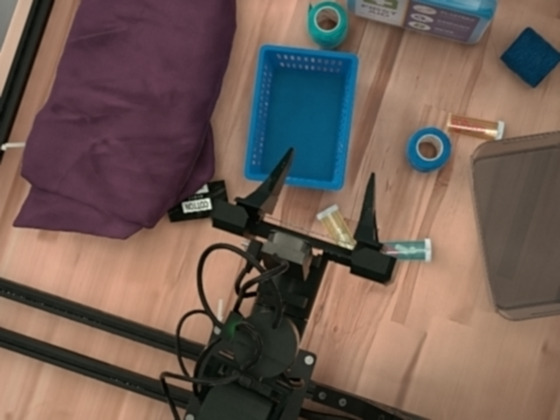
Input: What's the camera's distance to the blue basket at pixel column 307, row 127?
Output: Depth: 1.134m.
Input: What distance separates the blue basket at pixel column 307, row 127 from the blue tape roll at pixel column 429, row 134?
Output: Somewhere around 0.146m.
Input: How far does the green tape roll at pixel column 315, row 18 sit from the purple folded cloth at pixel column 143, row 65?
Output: It comes to 0.202m.
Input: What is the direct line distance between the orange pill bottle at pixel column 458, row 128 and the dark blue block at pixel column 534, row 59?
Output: Roughly 0.112m in a straight line.
